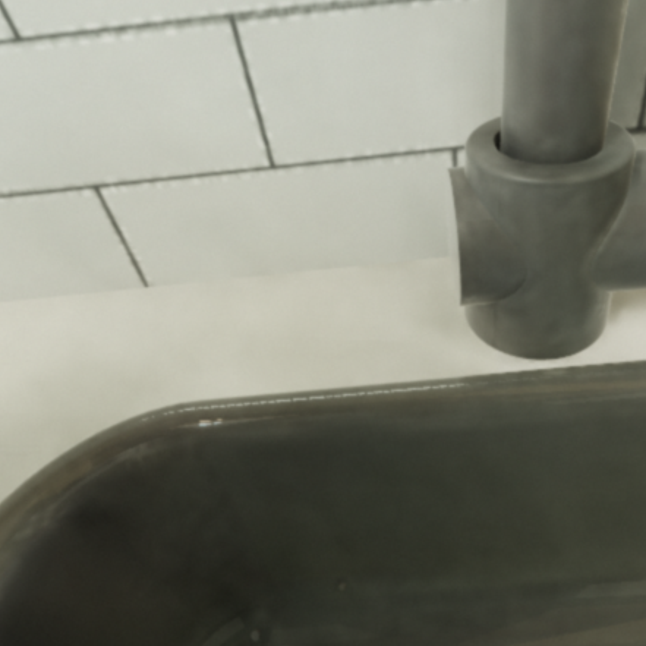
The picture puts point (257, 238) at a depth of 0.16 m.
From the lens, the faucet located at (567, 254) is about 0.10 m away.
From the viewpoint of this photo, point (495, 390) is 0.11 m away.
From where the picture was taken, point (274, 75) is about 0.12 m away.
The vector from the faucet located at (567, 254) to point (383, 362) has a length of 0.05 m.
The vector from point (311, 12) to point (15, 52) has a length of 0.07 m.
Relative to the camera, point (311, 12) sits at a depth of 0.11 m.
